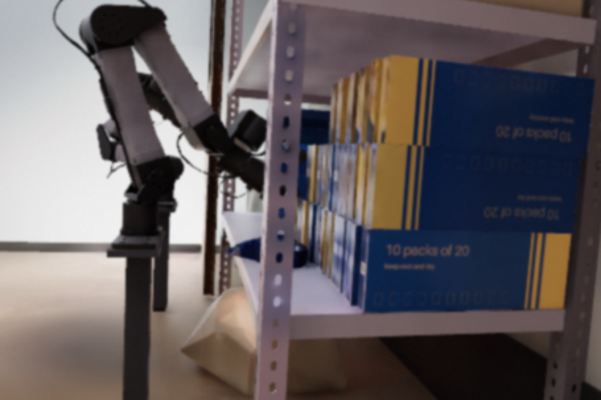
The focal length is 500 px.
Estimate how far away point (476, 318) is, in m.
0.635
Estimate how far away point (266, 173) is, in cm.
57.0
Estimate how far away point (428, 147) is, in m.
0.596
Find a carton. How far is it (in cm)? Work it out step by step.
Position in the image: (412, 189)
Edge pixels: (469, 230), (475, 150)
Span in the image = sqrt((475 - 469)**2 + (230 - 150)**2) = 80 px
True span ~ 9.9 cm
Depth = focal length * true span / span in the image = 500 * 9.9 / 80 = 61.9 cm
